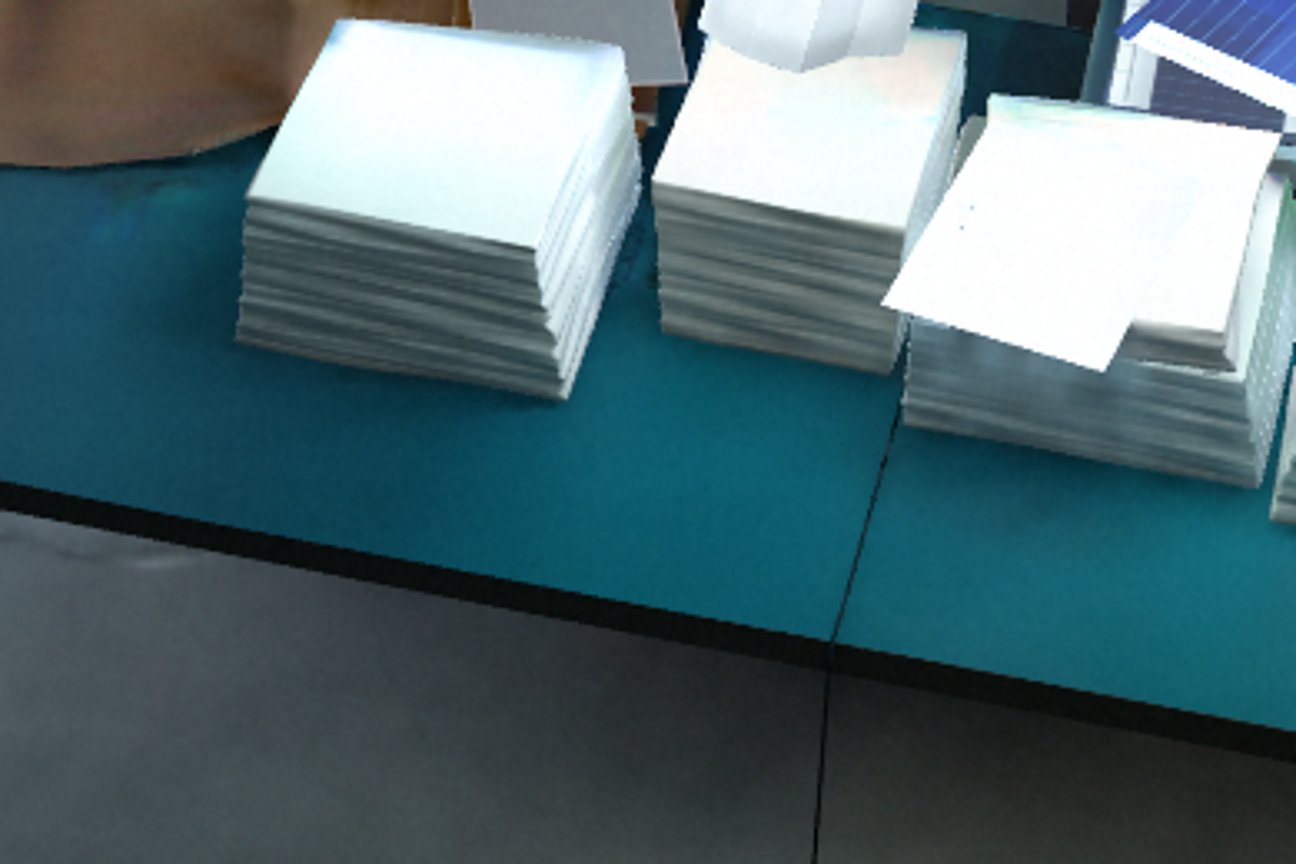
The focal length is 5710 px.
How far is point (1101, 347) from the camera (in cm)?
419.7
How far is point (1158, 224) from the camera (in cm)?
430.2
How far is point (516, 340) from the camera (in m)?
4.338
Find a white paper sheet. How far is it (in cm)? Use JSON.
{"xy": [1041, 237], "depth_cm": 429.2}
